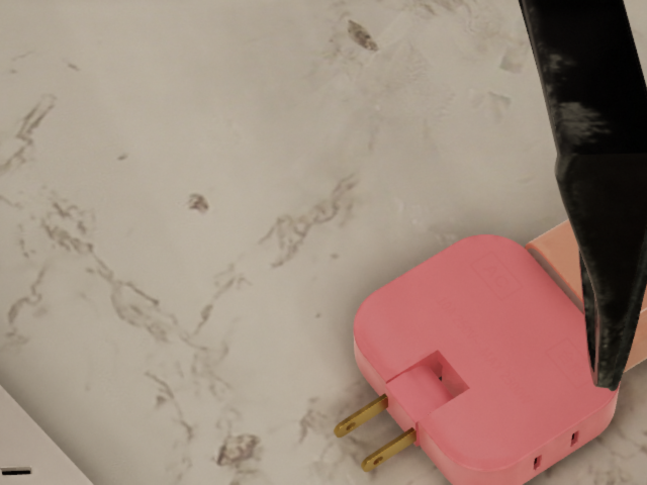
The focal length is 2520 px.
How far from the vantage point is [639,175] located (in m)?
0.513

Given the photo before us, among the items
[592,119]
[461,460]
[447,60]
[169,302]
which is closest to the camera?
[592,119]

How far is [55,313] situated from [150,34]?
0.346ft

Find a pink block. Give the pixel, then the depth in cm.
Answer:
[501,407], 67.3 cm

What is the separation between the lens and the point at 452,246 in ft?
2.299

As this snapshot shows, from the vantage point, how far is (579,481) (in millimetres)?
683

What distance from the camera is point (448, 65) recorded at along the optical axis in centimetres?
76.6

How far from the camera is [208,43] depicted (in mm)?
764

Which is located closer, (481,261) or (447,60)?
(481,261)

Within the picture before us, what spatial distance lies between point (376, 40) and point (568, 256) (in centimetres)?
11.3

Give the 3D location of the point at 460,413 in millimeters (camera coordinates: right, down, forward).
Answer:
(36, 46, 672)

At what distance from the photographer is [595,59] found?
1.722ft

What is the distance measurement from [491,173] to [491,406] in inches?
3.73

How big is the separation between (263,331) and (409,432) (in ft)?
0.183

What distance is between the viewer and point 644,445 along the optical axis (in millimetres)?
691

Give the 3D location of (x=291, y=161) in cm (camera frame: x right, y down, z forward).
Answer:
(-0.9, -2.4, 74.0)

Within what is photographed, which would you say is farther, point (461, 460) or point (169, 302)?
point (169, 302)

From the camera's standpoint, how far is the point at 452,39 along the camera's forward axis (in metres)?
0.772
